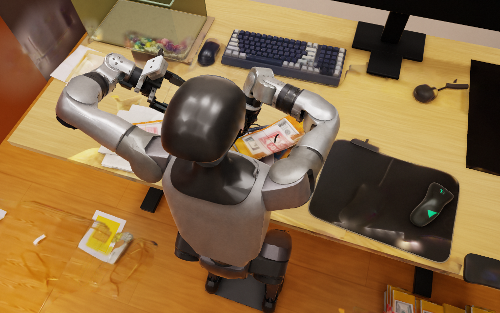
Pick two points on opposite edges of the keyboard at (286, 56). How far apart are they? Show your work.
Physical size: about 38.0 cm
Edge pixels: (227, 45), (342, 67)
Apparent size = sqrt((342 - 227)^2 + (67 - 45)^2) = 117 px
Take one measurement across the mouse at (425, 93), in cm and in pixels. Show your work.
Physical size: about 7.2 cm
Edge pixels: (413, 93), (438, 93)
Apparent size = 438 - 413 = 25 px
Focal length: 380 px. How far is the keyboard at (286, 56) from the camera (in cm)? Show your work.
Depth = focal length * physical size / apparent size = 380 * 38.0 / 117 = 123.4 cm
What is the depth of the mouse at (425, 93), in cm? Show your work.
Depth = focal length * physical size / apparent size = 380 * 7.2 / 25 = 109.4 cm
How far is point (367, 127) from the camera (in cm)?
111.5
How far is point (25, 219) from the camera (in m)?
1.825
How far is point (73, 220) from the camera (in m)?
1.815
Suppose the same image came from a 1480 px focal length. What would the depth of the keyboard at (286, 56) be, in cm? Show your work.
Depth = focal length * physical size / apparent size = 1480 * 38.0 / 117 = 480.7 cm
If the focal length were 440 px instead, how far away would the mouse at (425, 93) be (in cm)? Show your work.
Depth = focal length * physical size / apparent size = 440 * 7.2 / 25 = 126.7 cm
